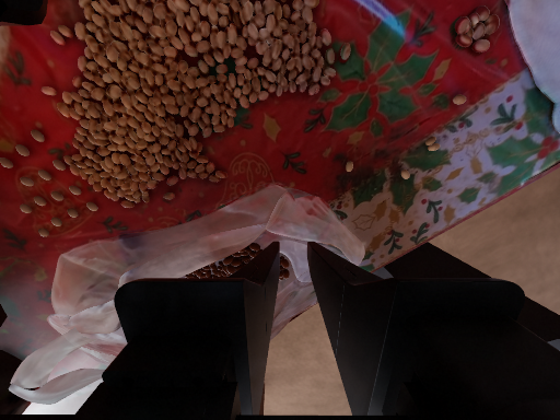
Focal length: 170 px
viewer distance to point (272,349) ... 1.287 m
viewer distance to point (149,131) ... 0.137 m
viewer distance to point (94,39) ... 0.120 m
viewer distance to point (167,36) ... 0.119 m
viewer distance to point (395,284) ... 0.036 m
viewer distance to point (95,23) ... 0.117 m
